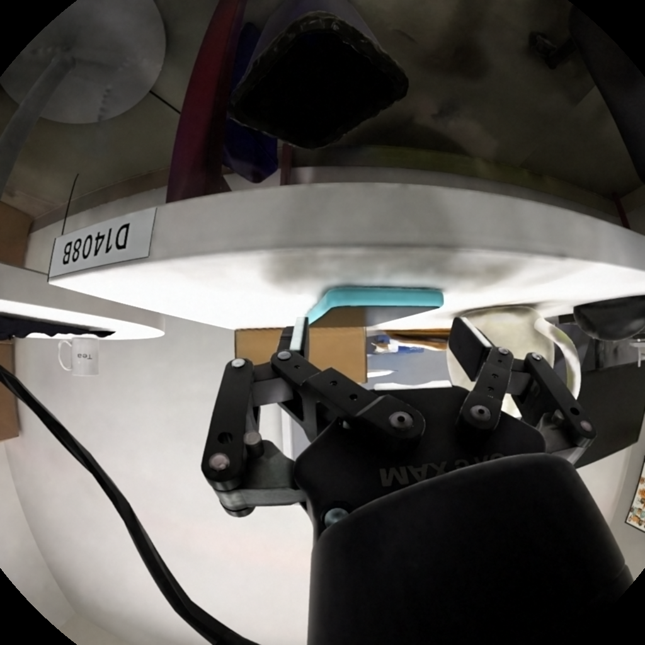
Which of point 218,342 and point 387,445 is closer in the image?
point 387,445

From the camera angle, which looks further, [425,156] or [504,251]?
[425,156]

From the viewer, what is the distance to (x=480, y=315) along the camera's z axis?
228 mm

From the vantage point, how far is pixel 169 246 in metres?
0.090

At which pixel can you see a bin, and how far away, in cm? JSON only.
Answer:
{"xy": [317, 79], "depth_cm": 45.0}

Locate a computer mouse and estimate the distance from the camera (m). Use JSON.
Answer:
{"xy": [596, 317], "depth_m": 0.184}

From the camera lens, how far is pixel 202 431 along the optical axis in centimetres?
84.8

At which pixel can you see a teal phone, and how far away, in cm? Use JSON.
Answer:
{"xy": [391, 307], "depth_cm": 14.7}

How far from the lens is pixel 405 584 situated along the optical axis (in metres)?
0.026

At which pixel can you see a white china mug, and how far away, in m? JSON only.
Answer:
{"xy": [88, 358], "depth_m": 0.518}

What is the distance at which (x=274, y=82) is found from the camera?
0.401 meters

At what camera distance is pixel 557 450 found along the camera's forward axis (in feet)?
0.215

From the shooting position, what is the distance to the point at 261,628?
2.421ft

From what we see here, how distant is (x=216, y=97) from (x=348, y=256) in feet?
0.837

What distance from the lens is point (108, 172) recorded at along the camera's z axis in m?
0.859

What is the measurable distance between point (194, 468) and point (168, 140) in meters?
1.214

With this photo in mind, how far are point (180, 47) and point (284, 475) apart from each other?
0.915m

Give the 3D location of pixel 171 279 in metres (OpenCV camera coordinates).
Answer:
(-0.069, -0.020, 0.113)

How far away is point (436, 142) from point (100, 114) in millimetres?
1225

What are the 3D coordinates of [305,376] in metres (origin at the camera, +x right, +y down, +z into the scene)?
(-0.006, 0.020, 0.102)
